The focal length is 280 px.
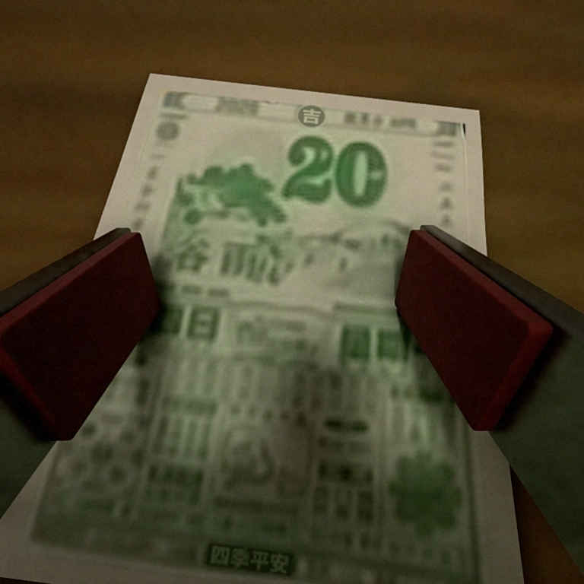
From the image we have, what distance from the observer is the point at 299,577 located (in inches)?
2.64

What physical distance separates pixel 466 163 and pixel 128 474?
14.1 cm

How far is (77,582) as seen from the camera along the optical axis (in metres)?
0.07

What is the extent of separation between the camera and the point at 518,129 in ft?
0.34

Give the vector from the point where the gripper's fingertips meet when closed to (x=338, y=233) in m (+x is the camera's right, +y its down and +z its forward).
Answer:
(0.019, -0.013, 0.012)

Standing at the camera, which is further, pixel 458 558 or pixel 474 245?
pixel 474 245

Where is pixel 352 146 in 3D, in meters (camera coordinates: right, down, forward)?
(0.022, -0.052, 0.099)

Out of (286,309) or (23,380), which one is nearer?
(23,380)

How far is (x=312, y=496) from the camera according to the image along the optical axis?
7.1 cm

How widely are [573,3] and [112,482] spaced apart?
0.821ft

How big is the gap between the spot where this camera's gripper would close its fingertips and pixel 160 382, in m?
0.04

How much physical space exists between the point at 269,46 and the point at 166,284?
4.16 inches

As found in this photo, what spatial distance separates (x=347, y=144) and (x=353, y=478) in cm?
10.5

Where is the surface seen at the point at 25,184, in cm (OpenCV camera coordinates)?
(-9.1, -3.7, 9.5)

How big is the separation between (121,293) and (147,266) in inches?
0.55

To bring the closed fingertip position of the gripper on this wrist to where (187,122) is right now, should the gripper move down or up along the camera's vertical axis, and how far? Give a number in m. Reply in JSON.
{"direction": "up", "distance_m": 0.056}

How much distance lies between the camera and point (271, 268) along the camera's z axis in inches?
3.37

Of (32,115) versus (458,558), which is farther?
(32,115)

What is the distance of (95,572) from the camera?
0.07 m

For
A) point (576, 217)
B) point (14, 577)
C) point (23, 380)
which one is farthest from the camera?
point (576, 217)

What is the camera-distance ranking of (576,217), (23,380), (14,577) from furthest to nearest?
(576,217), (14,577), (23,380)

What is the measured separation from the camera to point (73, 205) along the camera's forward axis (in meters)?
0.09

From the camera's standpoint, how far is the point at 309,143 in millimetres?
99

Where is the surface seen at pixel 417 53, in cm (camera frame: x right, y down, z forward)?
(5.1, -9.7, 11.3)

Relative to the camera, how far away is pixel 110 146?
0.10 meters

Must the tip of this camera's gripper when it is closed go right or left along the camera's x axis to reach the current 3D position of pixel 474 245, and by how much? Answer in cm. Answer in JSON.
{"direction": "right", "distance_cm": 6.3}

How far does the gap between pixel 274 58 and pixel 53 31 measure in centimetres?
9.1
